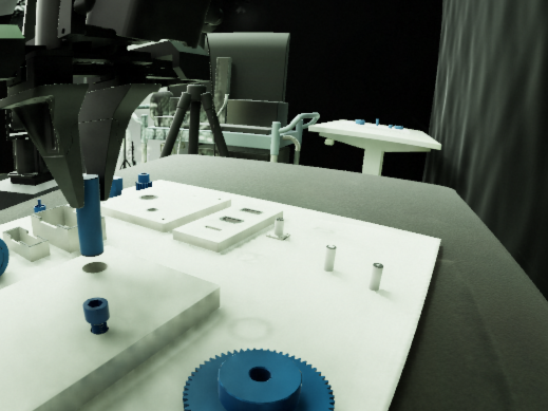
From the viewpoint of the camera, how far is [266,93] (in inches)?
64.47

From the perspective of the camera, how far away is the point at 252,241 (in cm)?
33.5

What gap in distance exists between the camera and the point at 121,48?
0.21 metres

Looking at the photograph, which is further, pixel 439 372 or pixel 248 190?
pixel 248 190

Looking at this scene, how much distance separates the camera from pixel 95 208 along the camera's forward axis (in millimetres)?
217

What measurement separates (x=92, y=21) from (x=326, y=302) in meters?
0.21

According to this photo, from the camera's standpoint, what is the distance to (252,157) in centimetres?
154.1

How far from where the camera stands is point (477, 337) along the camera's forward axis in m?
0.21

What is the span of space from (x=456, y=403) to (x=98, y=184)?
23.3cm

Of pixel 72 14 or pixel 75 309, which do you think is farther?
pixel 75 309

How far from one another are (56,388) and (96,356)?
0.085 ft

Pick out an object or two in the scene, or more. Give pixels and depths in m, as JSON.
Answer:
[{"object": "light stand", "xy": [192, 96], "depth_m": 0.999}, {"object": "table", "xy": [376, 151], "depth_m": 1.744}]

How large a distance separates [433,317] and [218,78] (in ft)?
5.21

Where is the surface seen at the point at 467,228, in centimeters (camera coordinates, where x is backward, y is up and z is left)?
(-44.6, -2.6, -24.4)

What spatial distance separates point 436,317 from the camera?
23.8cm

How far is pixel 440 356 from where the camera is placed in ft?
0.64

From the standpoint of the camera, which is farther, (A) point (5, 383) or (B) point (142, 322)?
(B) point (142, 322)

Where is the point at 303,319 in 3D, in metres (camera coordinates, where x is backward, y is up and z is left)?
(-0.219, -0.066, -0.017)
